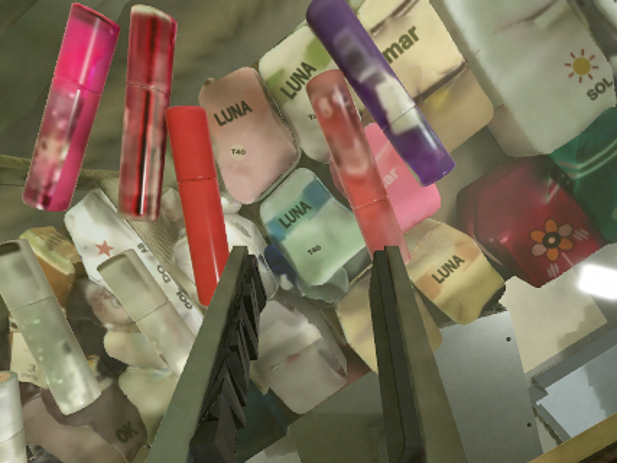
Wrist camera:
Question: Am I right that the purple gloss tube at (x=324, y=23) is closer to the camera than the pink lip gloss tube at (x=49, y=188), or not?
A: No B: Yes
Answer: B

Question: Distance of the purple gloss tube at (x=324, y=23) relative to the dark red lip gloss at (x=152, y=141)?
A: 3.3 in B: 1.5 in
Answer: A

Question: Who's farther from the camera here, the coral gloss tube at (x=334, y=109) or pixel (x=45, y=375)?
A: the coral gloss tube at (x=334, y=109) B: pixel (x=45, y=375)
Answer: B

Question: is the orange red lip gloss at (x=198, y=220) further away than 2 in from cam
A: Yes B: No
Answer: A

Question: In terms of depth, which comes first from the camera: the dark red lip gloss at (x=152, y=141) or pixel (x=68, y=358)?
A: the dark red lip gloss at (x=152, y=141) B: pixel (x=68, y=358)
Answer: A

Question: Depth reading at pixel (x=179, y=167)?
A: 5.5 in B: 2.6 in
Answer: A

